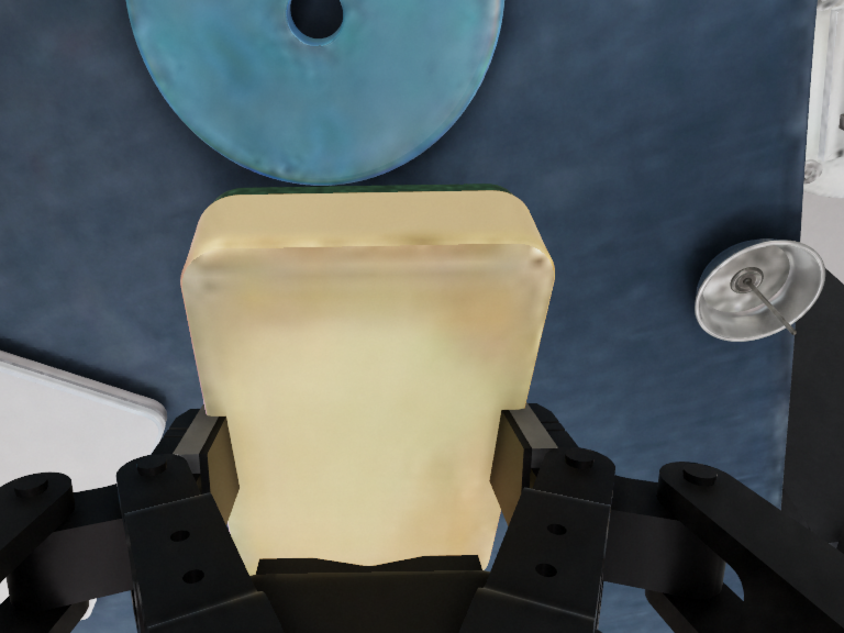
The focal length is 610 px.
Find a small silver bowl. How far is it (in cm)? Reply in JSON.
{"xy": [725, 308], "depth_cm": 25.5}
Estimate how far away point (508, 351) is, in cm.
12.5
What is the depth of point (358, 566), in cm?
8.5
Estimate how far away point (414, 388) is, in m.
0.13
